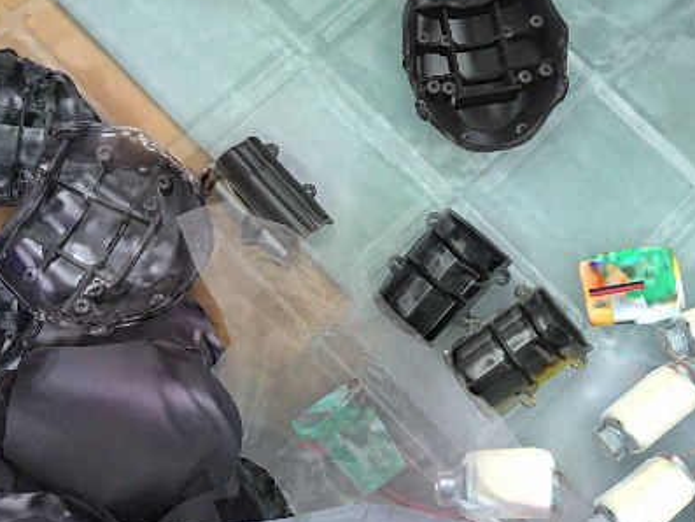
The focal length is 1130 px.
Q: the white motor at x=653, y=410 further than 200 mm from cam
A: yes
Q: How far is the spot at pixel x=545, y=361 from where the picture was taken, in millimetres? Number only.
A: 351
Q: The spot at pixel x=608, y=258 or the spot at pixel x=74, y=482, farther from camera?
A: spot at pixel x=608, y=258
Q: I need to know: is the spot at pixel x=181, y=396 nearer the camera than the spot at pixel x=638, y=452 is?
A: yes
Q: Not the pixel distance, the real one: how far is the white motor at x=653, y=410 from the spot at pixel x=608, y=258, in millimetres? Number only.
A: 52
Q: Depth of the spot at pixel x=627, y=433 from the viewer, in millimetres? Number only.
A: 336
